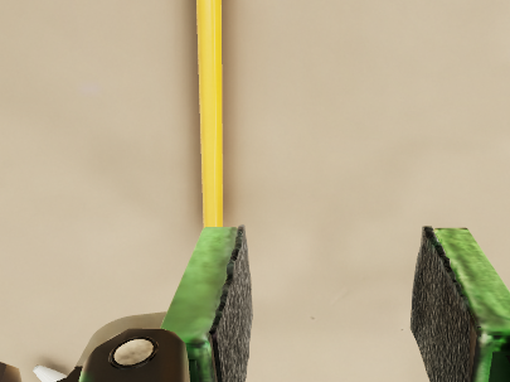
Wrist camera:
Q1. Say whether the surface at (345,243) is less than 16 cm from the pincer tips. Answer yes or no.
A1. yes

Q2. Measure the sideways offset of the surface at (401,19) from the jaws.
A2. 2.4 cm to the right

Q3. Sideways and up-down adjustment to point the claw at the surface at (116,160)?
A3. 7.5 cm to the left and 0.3 cm up

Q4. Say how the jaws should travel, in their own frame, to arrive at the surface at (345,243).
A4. 1.0 cm to the right, 3.6 cm down and 8.6 cm forward

